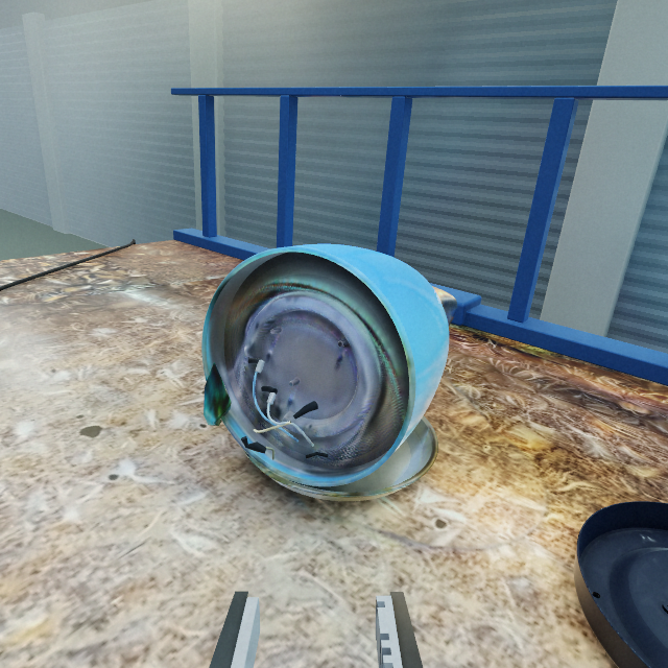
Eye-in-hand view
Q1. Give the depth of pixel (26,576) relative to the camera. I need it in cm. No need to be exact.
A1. around 26 cm

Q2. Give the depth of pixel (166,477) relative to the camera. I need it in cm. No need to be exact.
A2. around 34 cm

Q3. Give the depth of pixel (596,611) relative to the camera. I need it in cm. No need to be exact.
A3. around 24 cm

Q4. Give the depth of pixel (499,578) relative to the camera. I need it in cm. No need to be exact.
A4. around 28 cm

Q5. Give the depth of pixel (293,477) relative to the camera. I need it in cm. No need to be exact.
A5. around 32 cm

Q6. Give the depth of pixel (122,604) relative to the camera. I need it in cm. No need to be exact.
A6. around 25 cm

